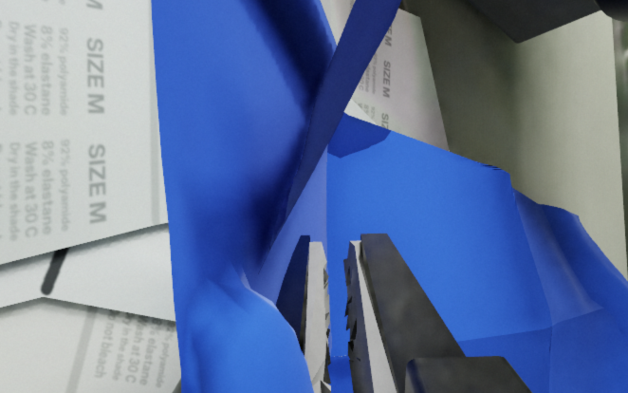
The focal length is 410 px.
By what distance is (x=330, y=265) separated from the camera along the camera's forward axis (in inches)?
4.15

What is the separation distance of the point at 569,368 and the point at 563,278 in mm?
38

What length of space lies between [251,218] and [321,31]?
3.6 cm

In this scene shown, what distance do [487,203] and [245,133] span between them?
0.131 m

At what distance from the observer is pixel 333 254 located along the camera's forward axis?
10.6 centimetres

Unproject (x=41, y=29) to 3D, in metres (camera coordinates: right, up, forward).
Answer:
(-0.060, 0.037, 0.098)

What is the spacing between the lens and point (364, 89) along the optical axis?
0.566ft

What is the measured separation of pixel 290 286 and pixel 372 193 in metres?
0.071

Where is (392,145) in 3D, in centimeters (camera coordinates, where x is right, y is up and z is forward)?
(2.4, 1.5, 12.4)

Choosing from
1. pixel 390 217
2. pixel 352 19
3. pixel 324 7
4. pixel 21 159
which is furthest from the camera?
pixel 324 7

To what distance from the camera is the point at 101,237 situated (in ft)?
0.324

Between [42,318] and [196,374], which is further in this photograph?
[42,318]

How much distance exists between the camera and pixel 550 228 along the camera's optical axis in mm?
230

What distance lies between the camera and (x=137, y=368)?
0.337 feet

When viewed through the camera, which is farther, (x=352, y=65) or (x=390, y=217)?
(x=390, y=217)

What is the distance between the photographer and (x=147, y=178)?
10.8 centimetres

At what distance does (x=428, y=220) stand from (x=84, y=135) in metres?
0.096

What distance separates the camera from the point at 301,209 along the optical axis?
0.223 feet

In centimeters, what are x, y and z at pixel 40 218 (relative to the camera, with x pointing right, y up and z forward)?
(-5.9, -0.5, 9.2)

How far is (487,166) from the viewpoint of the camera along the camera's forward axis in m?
0.155

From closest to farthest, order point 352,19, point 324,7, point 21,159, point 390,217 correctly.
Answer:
point 352,19 → point 21,159 → point 390,217 → point 324,7

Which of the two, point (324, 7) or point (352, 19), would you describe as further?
point (324, 7)

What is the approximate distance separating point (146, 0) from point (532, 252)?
0.153 metres
